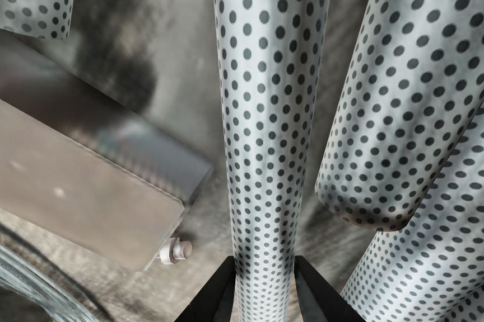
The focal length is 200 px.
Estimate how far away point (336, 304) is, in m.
0.070
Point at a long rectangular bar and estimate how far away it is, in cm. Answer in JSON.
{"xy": [51, 146], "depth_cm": 7.6}
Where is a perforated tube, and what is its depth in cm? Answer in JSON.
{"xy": [271, 156], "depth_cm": 6.2}
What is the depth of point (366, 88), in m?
0.062
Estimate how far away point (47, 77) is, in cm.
8.9
